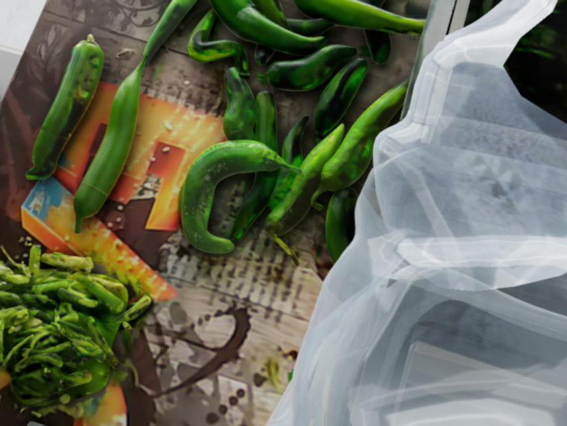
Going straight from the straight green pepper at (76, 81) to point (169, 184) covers 11.6 cm.
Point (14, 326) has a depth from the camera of 58.9 cm.
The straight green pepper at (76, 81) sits 62.6 cm from the camera.
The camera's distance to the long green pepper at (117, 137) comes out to 62.1 cm.
